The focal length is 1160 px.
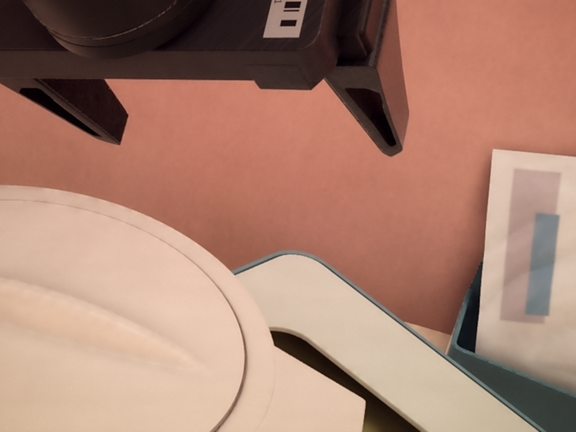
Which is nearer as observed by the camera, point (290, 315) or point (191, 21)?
point (191, 21)

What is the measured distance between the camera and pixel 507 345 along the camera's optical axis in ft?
1.85

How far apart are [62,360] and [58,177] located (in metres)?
0.41

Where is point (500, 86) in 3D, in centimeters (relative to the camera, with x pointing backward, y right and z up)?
(-55.4, 10.1, 6.2)

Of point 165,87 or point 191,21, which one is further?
point 165,87

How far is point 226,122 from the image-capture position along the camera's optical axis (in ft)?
2.00

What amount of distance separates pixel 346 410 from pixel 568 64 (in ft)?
1.01

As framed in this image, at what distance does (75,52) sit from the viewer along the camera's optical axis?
312 millimetres

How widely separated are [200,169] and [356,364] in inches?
8.73

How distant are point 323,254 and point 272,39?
341mm

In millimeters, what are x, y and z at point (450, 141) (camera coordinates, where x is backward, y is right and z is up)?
(-575, 80, 37)

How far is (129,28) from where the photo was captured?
0.30m

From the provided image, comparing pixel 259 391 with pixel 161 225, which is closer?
pixel 259 391

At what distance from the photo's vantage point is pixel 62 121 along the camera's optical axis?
644mm

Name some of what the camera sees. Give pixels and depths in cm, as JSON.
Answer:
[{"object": "blue grey tissue box", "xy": [501, 400], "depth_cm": 44.2}]

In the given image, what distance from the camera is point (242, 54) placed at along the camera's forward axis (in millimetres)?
299

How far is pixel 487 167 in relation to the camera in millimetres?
575

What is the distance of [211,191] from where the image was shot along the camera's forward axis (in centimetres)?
63.4
